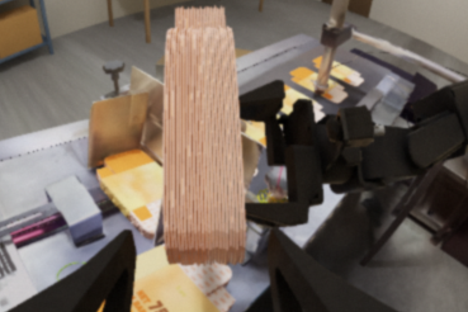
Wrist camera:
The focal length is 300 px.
Q1. Would a 0.3 m advance of the TCP along its approach vector fall short of the point at (266, 222)? Reply YES or NO.
A1. NO

Q2. The gripper tips — how far from the point at (292, 150)? Use m.
A2. 0.170 m

Q3. For the point at (266, 222), what's the left/right correction for the gripper? Use m.
A3. Right: 0.062 m

